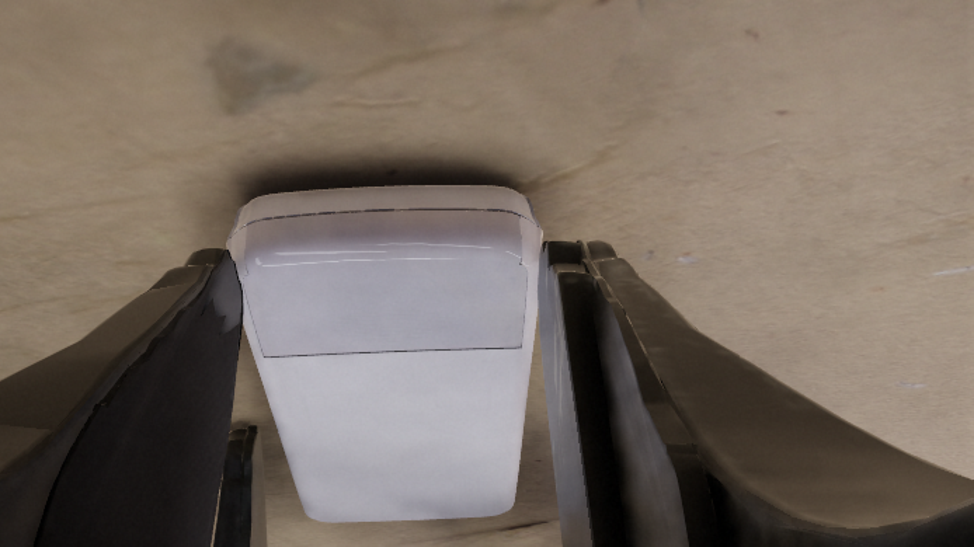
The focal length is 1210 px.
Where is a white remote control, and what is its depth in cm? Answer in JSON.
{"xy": [375, 453], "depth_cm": 26.9}
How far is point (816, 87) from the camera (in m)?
0.193
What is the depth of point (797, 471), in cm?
7.7
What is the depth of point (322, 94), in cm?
19.1
